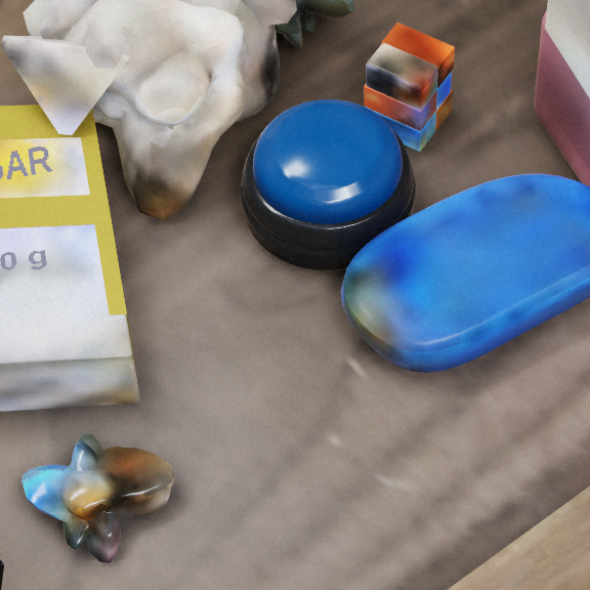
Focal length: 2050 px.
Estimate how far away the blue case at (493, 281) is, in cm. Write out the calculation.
Real size: about 8.0 cm
Endpoints: (448, 197), (521, 333)
Apparent size = sqrt((521 - 448)^2 + (333 - 197)^2) = 154 px
Distance from the camera = focal length * real size / apparent size = 2050 * 8.0 / 154 = 106.5 cm
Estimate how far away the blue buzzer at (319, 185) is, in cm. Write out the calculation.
Real size: about 8.9 cm
Endpoints: (255, 238), (391, 127)
Apparent size = sqrt((391 - 255)^2 + (238 - 127)^2) = 176 px
Distance from the camera = focal length * real size / apparent size = 2050 * 8.9 / 176 = 103.7 cm
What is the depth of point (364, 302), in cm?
99.3
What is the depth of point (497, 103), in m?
1.108
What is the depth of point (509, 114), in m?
1.103
